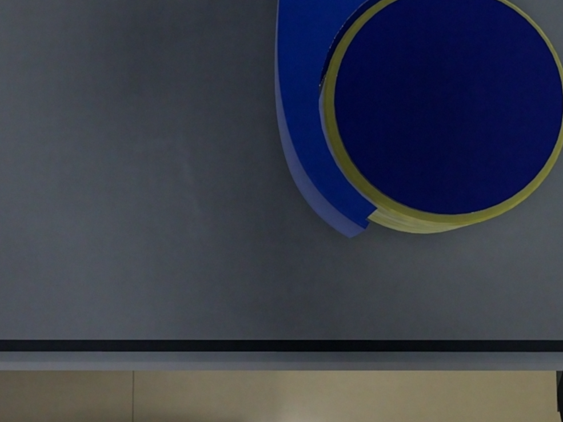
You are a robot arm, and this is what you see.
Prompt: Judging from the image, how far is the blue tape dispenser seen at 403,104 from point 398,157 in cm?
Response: ~1.9cm

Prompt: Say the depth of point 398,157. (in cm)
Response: About 28.9cm from the camera.

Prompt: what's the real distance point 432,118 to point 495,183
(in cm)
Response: Straight line: 3.1cm.

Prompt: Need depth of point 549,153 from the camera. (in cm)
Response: Looks like 29.0cm.

